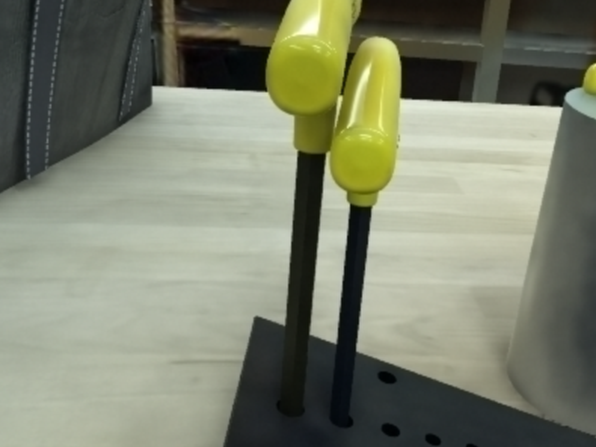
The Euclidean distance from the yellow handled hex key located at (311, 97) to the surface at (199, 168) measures 505 mm.
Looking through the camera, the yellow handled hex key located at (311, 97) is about 184 mm away.
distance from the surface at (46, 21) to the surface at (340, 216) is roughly 266 mm
